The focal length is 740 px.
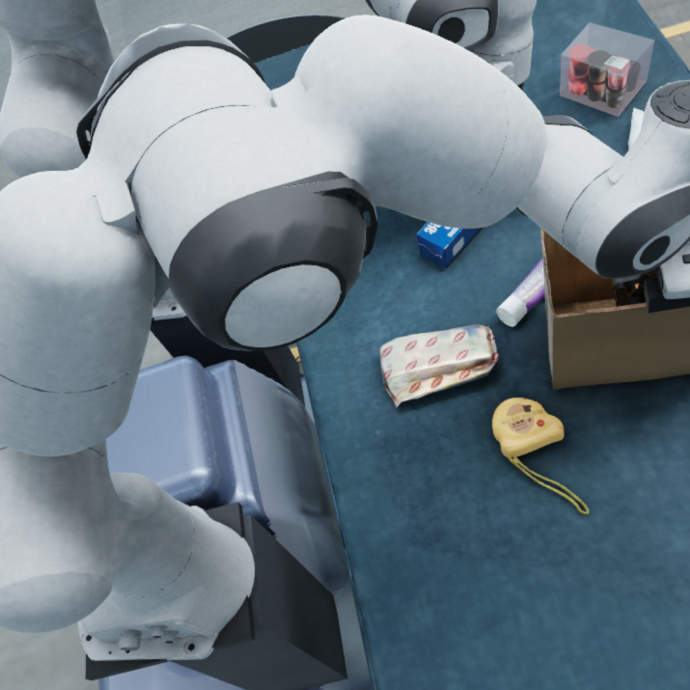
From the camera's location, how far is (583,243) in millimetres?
662

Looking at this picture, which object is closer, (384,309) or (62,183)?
(62,183)

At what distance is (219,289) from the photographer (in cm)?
38.3

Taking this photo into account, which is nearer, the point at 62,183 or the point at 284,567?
the point at 62,183

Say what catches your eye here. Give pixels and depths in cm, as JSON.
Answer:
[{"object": "yellow tape measure", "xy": [515, 420], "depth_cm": 88.9}, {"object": "clear box", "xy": [598, 87], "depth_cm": 113.7}, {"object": "red patterned cream packet", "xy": [444, 362], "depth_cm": 95.2}]

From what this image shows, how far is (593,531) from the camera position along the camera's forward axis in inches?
32.61

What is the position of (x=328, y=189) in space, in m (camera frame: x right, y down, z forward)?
(-0.008, -0.081, 0.397)

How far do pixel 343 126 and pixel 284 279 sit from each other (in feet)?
0.323

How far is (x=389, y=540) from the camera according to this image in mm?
881

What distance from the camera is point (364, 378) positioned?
3.316 ft

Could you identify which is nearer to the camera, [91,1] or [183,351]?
[91,1]

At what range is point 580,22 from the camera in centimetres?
129.1

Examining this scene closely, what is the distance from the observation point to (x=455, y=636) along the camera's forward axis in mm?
804

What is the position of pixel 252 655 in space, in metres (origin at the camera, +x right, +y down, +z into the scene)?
(-0.123, 0.413, 0.978)

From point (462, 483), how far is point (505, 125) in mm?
532

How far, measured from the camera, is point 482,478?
2.935ft

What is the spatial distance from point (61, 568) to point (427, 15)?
0.674 meters

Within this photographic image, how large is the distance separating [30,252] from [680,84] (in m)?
0.543
